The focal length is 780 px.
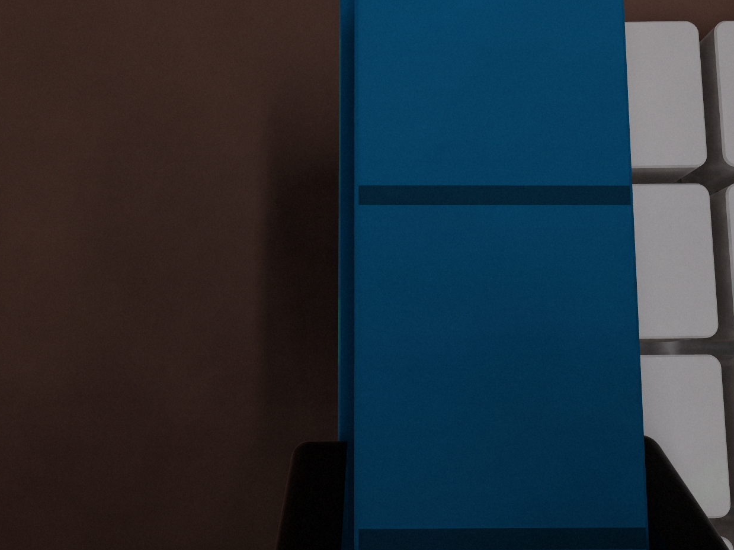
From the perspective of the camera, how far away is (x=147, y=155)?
0.172m

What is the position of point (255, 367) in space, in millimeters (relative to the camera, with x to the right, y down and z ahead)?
(-24, 20, 166)

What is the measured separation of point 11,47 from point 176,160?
46 millimetres

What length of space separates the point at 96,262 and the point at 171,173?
0.082 feet

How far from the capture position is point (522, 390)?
73mm

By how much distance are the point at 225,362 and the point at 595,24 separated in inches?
4.42

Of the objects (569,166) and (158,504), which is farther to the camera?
(158,504)

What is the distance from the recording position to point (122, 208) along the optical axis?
170 millimetres

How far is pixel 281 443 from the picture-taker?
16.4cm

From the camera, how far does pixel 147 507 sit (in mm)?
163

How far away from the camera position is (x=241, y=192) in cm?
17.1

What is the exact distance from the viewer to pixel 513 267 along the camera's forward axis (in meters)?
0.074

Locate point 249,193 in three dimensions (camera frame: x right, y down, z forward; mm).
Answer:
(-26, -18, 171)

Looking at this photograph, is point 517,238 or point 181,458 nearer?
point 517,238

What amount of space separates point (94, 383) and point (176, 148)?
0.054 meters

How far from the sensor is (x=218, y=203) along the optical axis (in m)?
0.170

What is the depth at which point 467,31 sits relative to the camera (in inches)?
3.04

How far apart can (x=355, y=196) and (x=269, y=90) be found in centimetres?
10.6

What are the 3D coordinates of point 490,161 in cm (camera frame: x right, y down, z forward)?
(1.2, -1.1, 7.6)

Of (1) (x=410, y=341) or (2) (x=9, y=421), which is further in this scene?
(2) (x=9, y=421)

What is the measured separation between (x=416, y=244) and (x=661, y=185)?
0.285 ft
